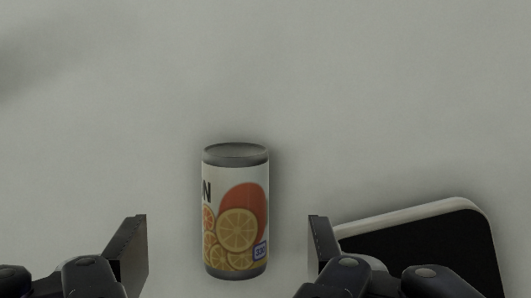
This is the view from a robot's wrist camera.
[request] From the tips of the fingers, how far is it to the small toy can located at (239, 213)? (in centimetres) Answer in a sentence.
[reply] From the end effector fingertips to the small toy can located at (239, 213) it is 2.9 centimetres.
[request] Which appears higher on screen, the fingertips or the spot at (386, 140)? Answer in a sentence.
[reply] In the shot, the spot at (386, 140) appears higher than the fingertips.
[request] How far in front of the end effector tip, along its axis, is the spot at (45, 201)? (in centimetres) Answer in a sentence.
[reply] Counting only the direction the gripper points, the spot at (45, 201) is ahead of the jaw tips by 5.7 centimetres.
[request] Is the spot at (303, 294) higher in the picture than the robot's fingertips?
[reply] No.
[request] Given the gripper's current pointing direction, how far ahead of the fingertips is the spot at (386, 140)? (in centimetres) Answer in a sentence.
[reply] Counting only the direction the gripper points, the spot at (386, 140) is ahead of the jaw tips by 5.6 centimetres.
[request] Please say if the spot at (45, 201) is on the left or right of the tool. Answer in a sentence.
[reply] With the gripper as reference, the spot at (45, 201) sits to the left.
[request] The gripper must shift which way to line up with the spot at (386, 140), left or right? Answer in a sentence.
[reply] Horizontally, the spot at (386, 140) is offset from the gripper to the right.
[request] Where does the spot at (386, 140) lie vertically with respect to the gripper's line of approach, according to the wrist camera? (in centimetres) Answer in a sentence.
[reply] Looking through the wrist camera, the vertical separation between the gripper's forward line and the spot at (386, 140) is 2.2 centimetres up.
